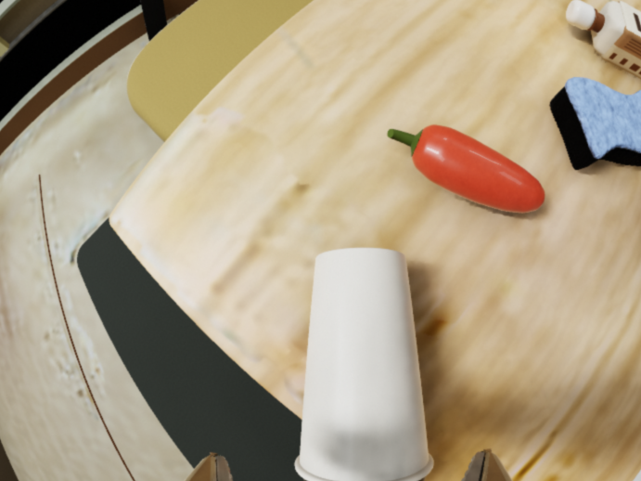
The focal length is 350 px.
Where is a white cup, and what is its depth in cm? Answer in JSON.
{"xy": [356, 310], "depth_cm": 20.1}
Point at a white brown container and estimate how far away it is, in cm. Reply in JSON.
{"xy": [622, 33], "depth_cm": 25.1}
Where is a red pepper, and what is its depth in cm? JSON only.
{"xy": [517, 187], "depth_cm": 24.2}
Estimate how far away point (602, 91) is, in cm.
25.0
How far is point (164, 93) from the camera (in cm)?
68.4
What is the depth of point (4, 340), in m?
0.713
